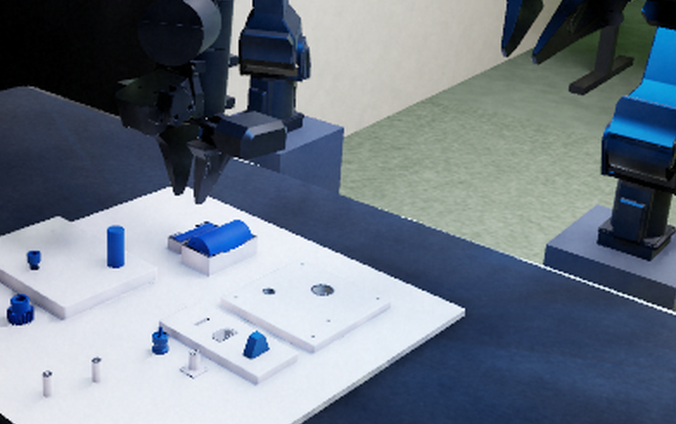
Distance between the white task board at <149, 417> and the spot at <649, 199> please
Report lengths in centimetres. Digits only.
56.9

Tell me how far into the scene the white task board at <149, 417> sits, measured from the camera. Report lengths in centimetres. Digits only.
76.6

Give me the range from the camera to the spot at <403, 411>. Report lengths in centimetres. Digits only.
81.0

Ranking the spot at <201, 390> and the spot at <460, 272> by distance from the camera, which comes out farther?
spot at <460, 272>

